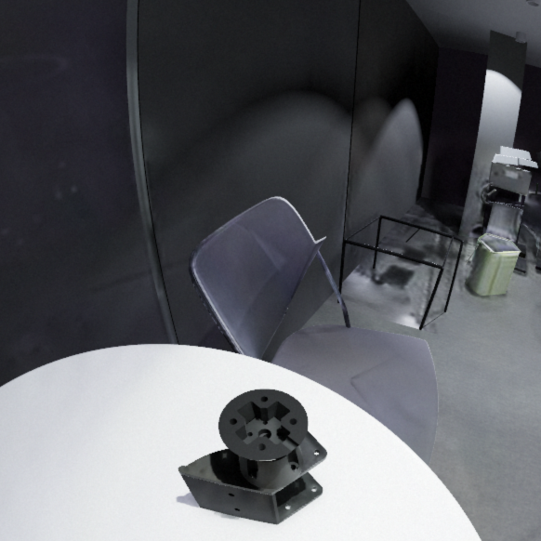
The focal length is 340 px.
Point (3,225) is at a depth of 687 mm.
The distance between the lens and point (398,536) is 269 mm.
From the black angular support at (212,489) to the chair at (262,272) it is 532 mm.
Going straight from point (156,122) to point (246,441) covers 995 mm.
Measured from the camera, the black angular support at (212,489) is 282 mm away.
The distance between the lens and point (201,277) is 598 mm.
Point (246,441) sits 262 mm from the camera.
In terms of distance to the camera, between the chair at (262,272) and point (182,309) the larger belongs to point (182,309).
